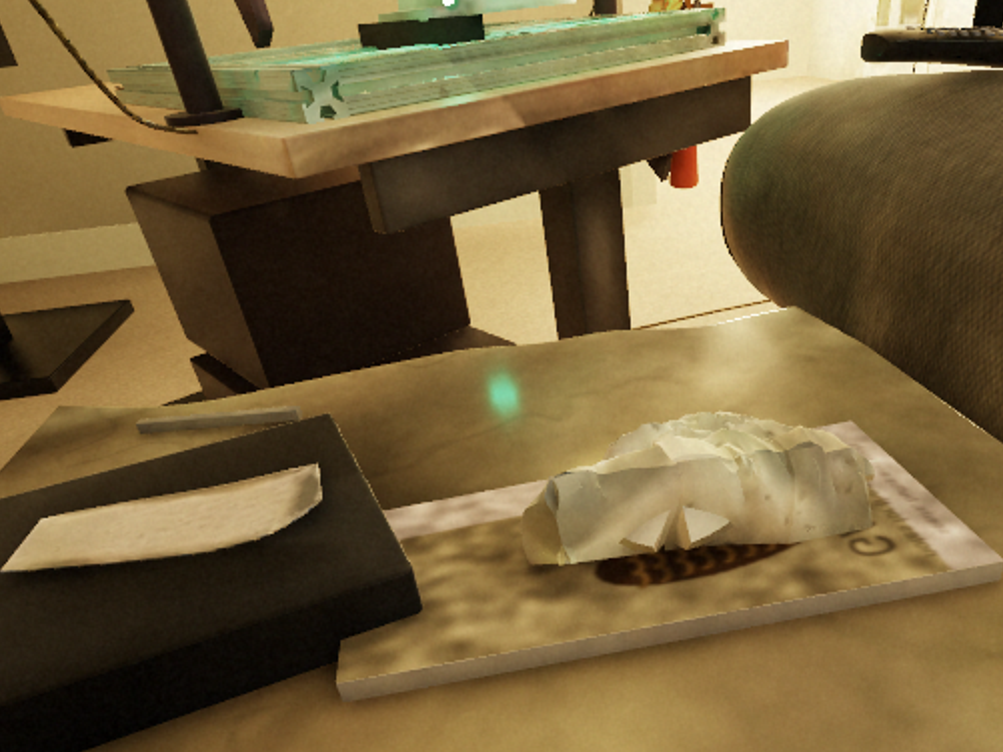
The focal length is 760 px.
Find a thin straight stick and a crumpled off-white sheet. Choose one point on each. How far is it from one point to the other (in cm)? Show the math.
Thin straight stick: pixel (163, 425), depth: about 43.8 cm
Crumpled off-white sheet: pixel (809, 499), depth: about 28.5 cm
Offset across the image: about 33.5 cm
Depth offset = 43.8 - 28.5 = 15.3 cm
Straight-line distance = sqrt(offset across the image^2 + depth offset^2) = sqrt(33.5^2 + 15.3^2) = 36.8 cm
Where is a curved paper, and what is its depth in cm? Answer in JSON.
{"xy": [135, 541], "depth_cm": 29.2}
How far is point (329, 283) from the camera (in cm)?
124.9
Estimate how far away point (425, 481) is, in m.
0.375
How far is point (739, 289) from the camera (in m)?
2.404
